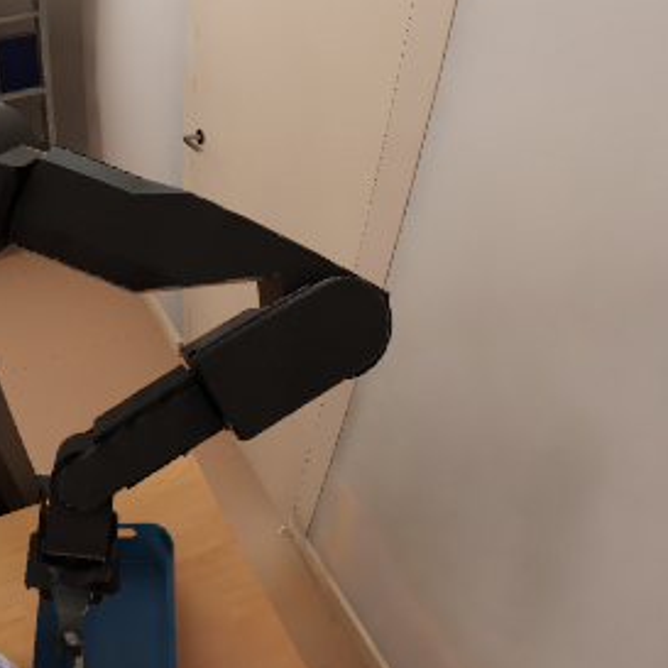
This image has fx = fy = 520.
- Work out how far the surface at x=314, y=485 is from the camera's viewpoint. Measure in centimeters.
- Approx. 135.2 cm.
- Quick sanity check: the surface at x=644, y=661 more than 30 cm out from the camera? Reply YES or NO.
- YES.
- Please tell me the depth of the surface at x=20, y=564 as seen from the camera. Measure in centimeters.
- Approx. 61.8 cm.
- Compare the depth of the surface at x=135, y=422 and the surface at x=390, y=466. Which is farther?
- The surface at x=390, y=466.
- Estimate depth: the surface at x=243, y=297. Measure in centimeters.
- Approx. 145.6 cm.
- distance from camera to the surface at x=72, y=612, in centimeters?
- Approx. 40.2 cm.
